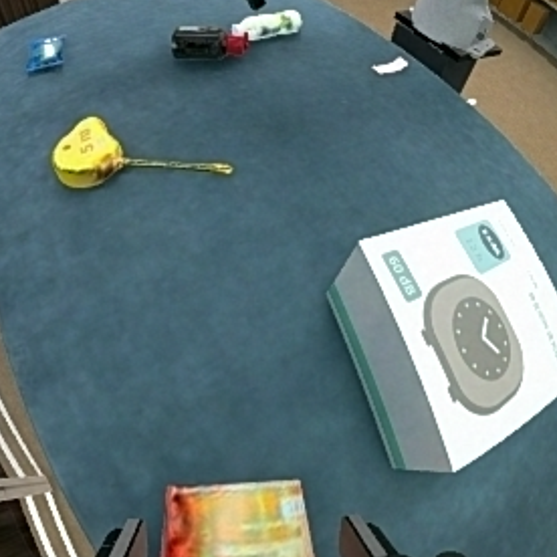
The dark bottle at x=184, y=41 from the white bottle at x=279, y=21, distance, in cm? 16.5 cm.
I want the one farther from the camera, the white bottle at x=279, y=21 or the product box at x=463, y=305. The white bottle.
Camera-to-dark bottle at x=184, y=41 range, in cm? 41.8 cm.
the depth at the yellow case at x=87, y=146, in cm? 33.2 cm.
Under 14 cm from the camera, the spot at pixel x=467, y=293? No.
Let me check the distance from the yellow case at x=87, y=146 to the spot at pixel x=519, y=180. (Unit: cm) 55.1 cm.
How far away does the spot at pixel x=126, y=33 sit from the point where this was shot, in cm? 48.6 cm.
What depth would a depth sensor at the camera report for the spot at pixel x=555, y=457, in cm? 28.5 cm.
